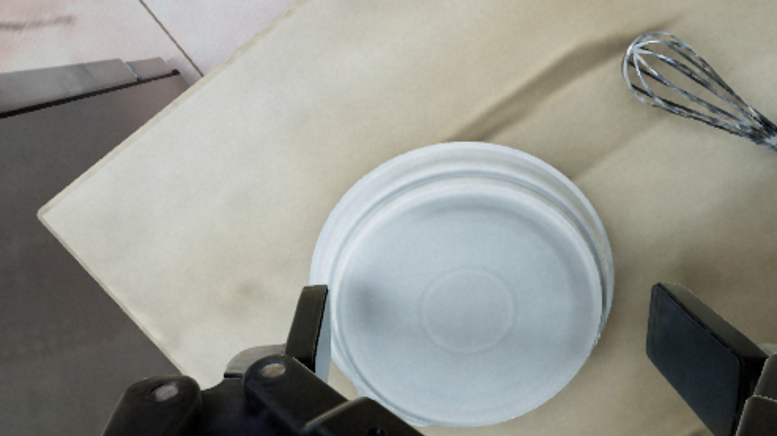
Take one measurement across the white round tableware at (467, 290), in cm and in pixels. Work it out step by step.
Real span: about 8.8 cm
Edge pixels: (424, 146), (506, 419)
Span in the image = sqrt((506 - 424)^2 + (419 - 146)^2) = 285 px
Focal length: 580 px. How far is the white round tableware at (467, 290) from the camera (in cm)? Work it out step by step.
Depth = focal length * real span / span in the image = 580 * 8.8 / 285 = 17.9 cm
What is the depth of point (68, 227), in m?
0.18
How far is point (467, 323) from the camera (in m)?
0.17
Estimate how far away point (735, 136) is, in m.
0.17
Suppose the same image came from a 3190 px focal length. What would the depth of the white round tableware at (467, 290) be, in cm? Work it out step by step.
Depth = focal length * real span / span in the image = 3190 * 8.8 / 285 = 98.5 cm
